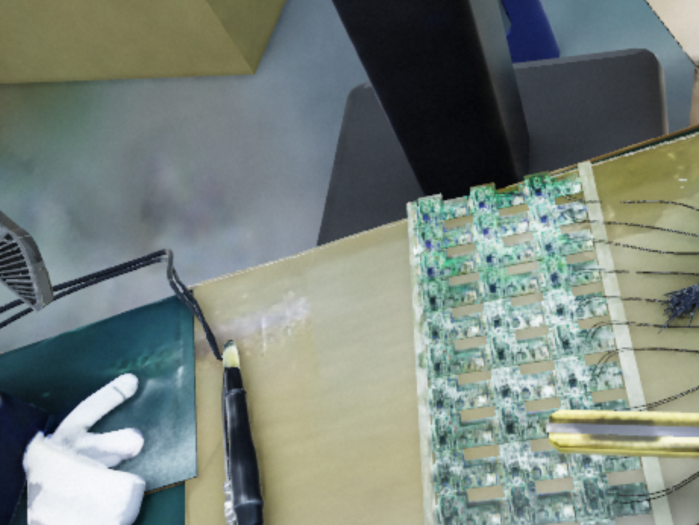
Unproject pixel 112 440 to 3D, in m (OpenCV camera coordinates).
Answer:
(-0.170, 0.129, 0.529)

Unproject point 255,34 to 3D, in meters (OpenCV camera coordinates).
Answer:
(-0.244, -0.600, 1.882)

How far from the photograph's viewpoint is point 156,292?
1.635m

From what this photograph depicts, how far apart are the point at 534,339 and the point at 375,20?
18.12 inches

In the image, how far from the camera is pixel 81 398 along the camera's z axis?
0.572 metres

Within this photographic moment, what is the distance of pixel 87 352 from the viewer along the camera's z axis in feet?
1.946

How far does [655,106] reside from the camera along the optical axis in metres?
1.093

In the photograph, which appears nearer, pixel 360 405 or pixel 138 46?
pixel 360 405

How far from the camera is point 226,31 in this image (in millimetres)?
1771

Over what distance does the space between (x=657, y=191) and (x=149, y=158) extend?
158.5 cm

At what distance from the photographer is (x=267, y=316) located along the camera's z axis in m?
0.549

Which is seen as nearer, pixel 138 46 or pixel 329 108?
pixel 329 108

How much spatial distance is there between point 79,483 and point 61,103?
1.843 metres

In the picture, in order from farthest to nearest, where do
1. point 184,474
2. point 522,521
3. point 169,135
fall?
point 169,135, point 184,474, point 522,521

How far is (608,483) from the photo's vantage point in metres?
0.403

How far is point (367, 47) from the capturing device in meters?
0.819

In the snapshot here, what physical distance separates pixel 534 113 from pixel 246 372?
31.98 inches
